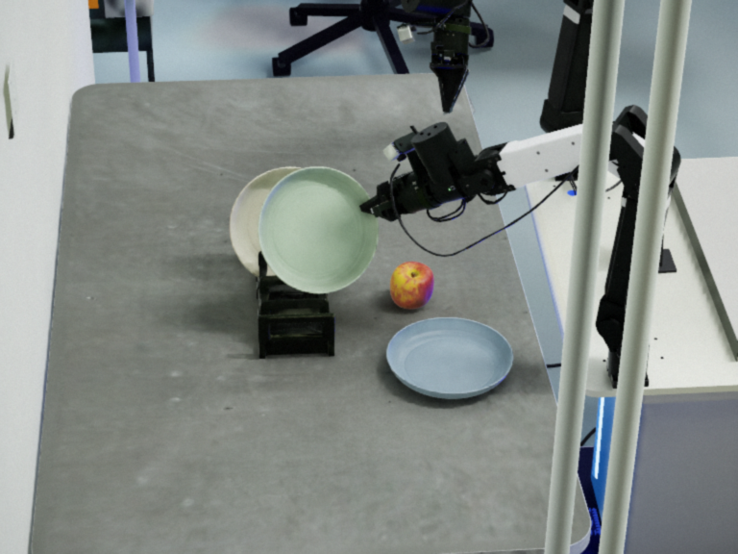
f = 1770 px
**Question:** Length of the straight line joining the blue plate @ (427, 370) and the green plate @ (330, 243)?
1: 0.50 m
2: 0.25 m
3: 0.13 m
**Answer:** 2

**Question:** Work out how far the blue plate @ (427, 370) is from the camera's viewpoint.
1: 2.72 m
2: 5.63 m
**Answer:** 1

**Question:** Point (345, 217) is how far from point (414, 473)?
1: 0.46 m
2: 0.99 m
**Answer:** 1

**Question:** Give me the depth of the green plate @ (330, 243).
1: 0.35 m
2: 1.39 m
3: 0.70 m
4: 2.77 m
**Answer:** 4

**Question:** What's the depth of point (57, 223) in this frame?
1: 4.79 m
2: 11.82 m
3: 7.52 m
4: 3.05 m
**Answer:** 4

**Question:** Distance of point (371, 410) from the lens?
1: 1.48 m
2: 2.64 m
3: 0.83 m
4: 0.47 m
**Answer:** 2

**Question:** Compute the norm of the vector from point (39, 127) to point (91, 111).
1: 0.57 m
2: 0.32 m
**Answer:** 1

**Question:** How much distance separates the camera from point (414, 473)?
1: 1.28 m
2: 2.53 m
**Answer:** 2

